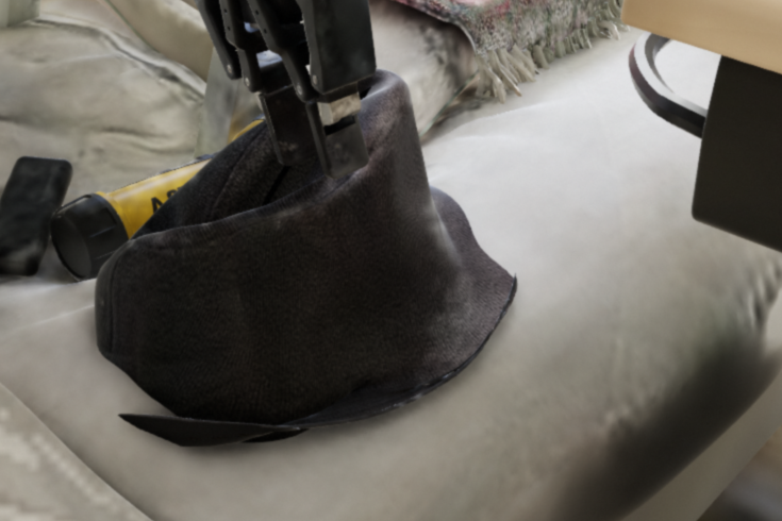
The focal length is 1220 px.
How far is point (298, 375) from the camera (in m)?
0.59
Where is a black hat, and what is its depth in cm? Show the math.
Location: (331, 331)
Opposite edges: (211, 159), (360, 419)
Size in pixels = sqrt((360 - 211)^2 + (419 - 159)^2) = 300 px
Physical size: about 16.2 cm
Depth = focal length * physical size / size in pixels = 1220 * 16.2 / 300 = 65.9 cm
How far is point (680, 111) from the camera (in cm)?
38.7
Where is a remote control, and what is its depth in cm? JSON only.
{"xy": [29, 192], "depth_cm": 76.8}
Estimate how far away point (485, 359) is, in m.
0.65
